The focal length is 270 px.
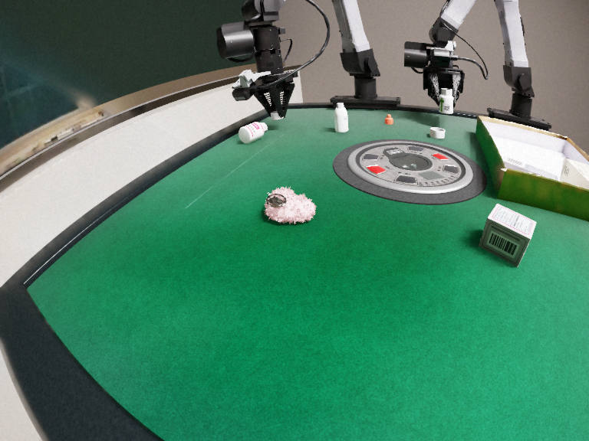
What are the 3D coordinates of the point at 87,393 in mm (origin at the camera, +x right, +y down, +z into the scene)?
(-139, 116, 115)

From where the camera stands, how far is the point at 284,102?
21.63 inches

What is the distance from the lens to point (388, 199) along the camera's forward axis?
0.289 meters

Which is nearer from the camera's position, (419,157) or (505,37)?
(419,157)

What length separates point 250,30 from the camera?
0.433 m

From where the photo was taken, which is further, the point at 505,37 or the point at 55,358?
the point at 505,37

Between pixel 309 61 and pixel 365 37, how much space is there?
10.30 inches

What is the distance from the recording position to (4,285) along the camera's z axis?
210mm

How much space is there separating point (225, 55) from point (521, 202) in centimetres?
54.4

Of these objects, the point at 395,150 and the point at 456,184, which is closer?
the point at 456,184

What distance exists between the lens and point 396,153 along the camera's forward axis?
39.4 cm

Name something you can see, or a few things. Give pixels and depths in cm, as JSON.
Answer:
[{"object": "small white medicine bottle", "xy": [254, 130], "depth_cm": 51.2}, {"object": "small medicine box", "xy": [505, 240], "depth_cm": 17.9}, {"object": "white pill bottle", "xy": [445, 96], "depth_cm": 46.5}]

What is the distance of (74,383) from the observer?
4.70 inches

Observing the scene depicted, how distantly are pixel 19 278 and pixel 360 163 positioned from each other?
0.518m

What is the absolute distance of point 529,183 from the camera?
0.755 ft

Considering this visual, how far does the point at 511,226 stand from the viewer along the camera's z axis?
0.173m

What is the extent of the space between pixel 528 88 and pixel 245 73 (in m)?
0.692

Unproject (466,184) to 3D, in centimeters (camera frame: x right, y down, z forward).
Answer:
(22.3, -4.6, 29.6)
